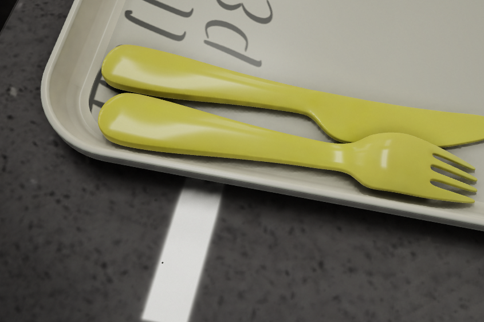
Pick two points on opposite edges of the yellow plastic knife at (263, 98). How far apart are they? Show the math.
Actual size ≈ 16.0 cm
Opposite edges: (102, 66), (475, 142)
Apparent size = sqrt((475 - 102)^2 + (142 - 66)^2) = 381 px
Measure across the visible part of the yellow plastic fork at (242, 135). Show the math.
Actual size ≈ 15.3 cm
Opposite edges: (99, 111), (472, 175)
Apparent size = sqrt((472 - 99)^2 + (175 - 111)^2) = 378 px
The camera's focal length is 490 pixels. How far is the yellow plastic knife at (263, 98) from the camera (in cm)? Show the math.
Distance from the camera = focal length * actual size / apparent size = 490 * 16.0 / 381 = 20.6 cm
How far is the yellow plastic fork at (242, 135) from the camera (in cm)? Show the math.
Distance from the camera = focal length * actual size / apparent size = 490 * 15.3 / 378 = 19.8 cm
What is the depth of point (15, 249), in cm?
18.8
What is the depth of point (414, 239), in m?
0.199
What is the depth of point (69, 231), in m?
0.192
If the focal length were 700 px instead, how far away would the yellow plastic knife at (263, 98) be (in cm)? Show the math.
Distance from the camera = focal length * actual size / apparent size = 700 * 16.0 / 381 = 29.4 cm
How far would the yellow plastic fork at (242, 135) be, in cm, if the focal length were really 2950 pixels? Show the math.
Distance from the camera = focal length * actual size / apparent size = 2950 * 15.3 / 378 = 119.4 cm
